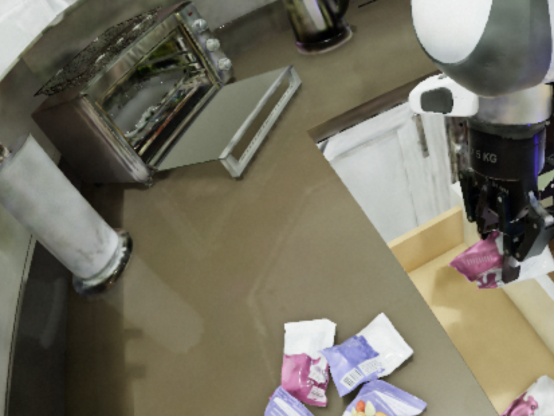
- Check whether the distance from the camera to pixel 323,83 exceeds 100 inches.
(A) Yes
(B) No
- (B)
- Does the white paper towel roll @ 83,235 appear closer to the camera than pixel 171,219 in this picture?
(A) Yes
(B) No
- (A)
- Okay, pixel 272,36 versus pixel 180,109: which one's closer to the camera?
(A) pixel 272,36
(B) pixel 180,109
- (B)
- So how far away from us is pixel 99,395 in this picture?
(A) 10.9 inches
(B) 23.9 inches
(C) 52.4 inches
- (B)
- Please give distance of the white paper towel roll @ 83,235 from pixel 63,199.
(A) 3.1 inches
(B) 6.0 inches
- (A)
